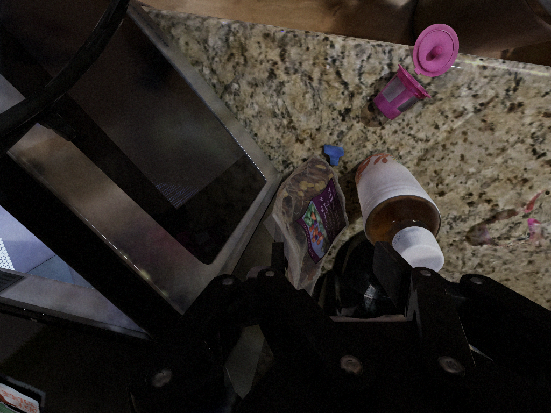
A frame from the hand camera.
> What distance is the blue clip at pixel x=334, y=152 from the camera at?
36.3 cm
> Which is more close to camera, the spot at pixel x=161, y=345 or the snack packet at pixel x=311, y=232?
the spot at pixel x=161, y=345
> At what distance from the camera does the spot at pixel x=210, y=308 appear?
9.5 cm
> Between the spot at pixel x=533, y=16 and the spot at pixel x=78, y=329, which is further from where the shot was taken?
the spot at pixel x=533, y=16
> Estimate the camera's range to the spot at pixel x=491, y=264.
39.4 cm
> depth from camera for the spot at pixel x=380, y=219
22.5 cm
> Guess how far the spot at pixel x=482, y=312 is from the lens.
10.7 cm
